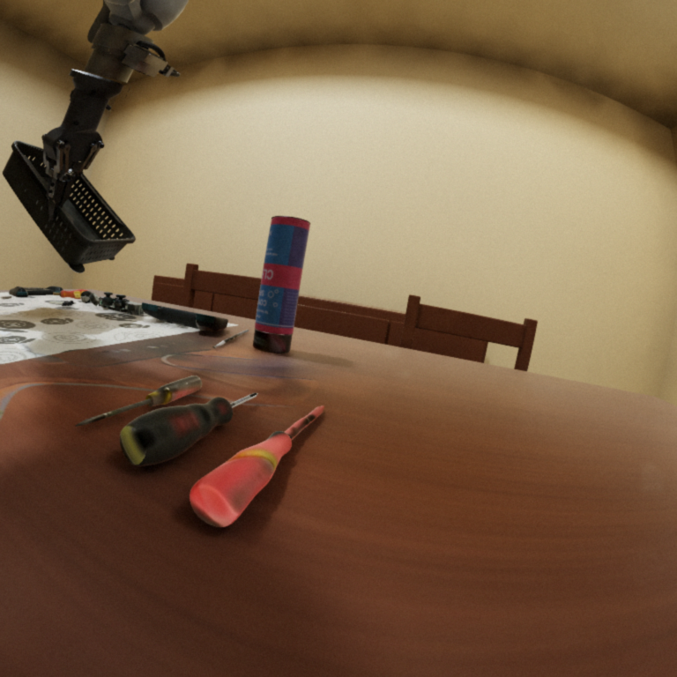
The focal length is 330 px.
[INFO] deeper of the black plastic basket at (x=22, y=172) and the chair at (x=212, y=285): The chair.
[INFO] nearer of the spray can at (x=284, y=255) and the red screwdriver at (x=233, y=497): The red screwdriver.
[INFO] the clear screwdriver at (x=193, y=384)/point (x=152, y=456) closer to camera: Point (x=152, y=456).
